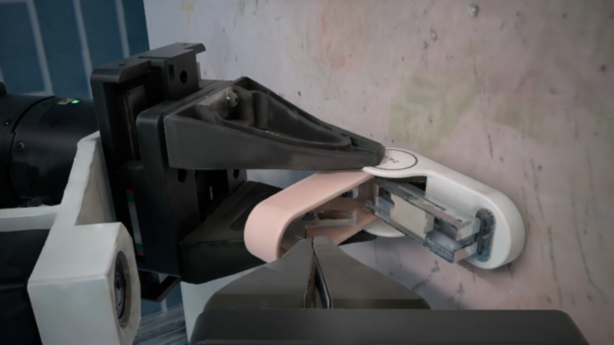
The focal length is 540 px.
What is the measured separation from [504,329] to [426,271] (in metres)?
0.132

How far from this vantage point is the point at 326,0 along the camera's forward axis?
0.796ft

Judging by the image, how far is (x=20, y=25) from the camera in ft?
1.659

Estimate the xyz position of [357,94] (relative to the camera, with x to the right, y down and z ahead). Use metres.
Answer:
(0.022, -0.034, 0.238)

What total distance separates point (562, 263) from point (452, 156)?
0.171ft

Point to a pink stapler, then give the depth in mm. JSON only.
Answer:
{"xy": [310, 208], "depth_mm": 176}

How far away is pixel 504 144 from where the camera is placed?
17.5 centimetres

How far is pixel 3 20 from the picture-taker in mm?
497

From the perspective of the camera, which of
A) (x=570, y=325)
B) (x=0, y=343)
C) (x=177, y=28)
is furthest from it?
(x=177, y=28)

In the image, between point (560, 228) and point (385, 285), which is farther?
point (560, 228)

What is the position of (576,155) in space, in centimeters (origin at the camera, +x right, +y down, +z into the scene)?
(7.7, -0.5, 15.4)

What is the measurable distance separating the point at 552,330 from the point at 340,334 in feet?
0.120

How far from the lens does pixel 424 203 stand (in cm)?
18.6

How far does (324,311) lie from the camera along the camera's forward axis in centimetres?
9.8

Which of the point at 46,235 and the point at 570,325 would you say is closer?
the point at 570,325

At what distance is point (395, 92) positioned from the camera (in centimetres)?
21.6

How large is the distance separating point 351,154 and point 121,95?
8.7cm

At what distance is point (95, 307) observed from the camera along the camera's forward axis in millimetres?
139
